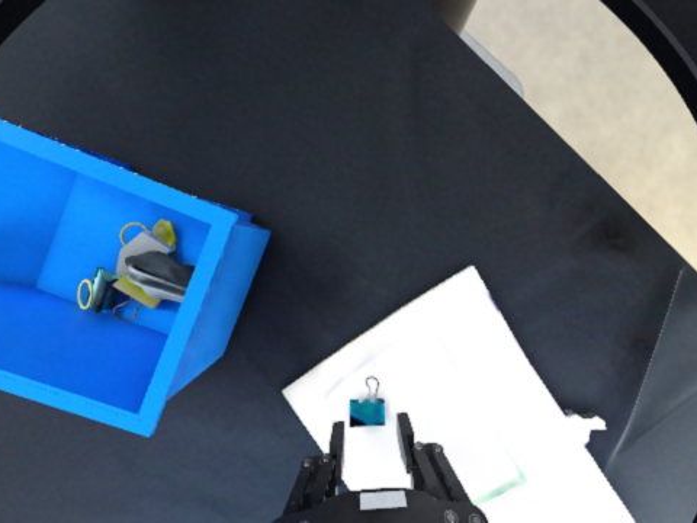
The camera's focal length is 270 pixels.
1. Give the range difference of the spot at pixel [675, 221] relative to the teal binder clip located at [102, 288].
Just about 26.6 inches.
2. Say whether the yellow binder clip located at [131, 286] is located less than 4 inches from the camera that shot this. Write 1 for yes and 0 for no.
0
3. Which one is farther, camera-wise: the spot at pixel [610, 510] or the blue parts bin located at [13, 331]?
I'd go with the spot at pixel [610, 510].
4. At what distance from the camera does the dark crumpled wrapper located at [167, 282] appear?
It's 7.7 inches away.
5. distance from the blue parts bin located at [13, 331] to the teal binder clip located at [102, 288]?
Somewhere around 1.6 inches.
